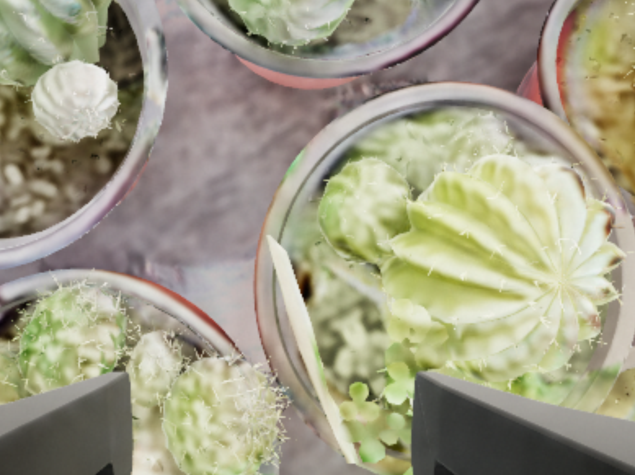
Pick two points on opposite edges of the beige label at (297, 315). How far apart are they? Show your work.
Real size: about 6.4 cm
Opposite edges: (270, 235), (349, 463)
Size in pixels = sqrt((349 - 270)^2 + (463 - 235)^2) = 241 px
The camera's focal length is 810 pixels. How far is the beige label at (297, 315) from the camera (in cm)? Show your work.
Distance from the camera = focal length * real size / size in pixels = 810 * 6.4 / 241 = 21.5 cm
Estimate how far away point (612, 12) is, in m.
0.271
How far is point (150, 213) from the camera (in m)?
0.333
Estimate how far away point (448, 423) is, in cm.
9.5
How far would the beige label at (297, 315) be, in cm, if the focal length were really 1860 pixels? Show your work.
Distance from the camera = focal length * real size / size in pixels = 1860 * 6.4 / 241 = 49.4 cm
